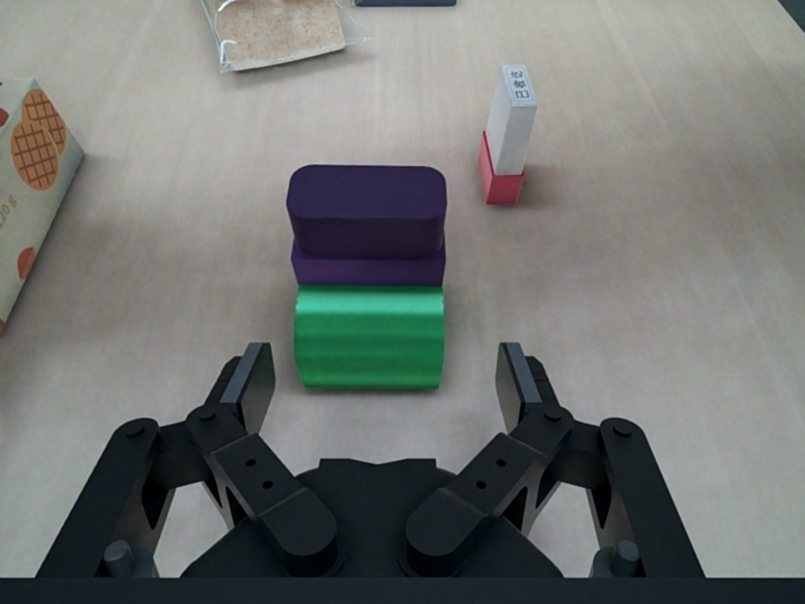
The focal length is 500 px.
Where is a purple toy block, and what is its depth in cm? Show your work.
Location: (333, 215)
Edge pixels: (290, 224), (443, 226)
Apparent size = √((443 - 290)² + (226 - 224)²) = 153 px
Real size ≈ 5.7 cm
Distance = focal length · real size / apparent size = 500 · 5.7 / 153 = 18.6 cm
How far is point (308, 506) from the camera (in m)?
0.109
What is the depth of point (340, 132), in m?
0.324
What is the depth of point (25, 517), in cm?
19.8
